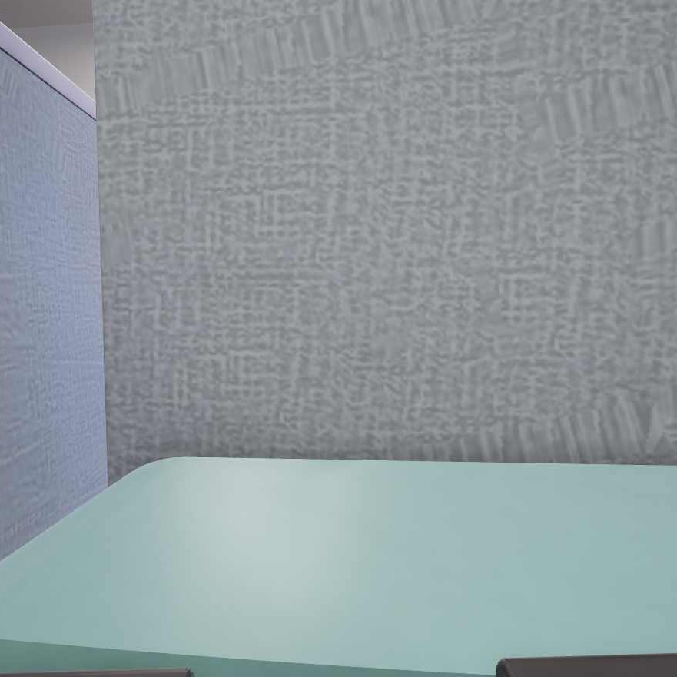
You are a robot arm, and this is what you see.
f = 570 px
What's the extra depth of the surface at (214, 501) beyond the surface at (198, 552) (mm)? 27 millimetres
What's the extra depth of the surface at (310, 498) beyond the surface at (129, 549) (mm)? 28 millimetres
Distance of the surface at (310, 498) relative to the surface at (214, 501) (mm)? 24 millimetres
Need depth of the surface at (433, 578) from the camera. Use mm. 104 millimetres
